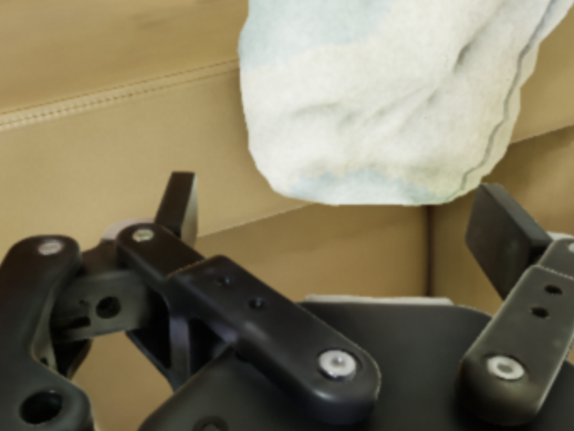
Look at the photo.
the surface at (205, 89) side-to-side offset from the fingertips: 5.2 centimetres left
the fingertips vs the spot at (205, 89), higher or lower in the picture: Lower
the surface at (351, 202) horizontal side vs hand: Right
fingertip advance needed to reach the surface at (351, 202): 9.5 centimetres
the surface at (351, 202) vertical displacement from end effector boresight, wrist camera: 5.3 centimetres down
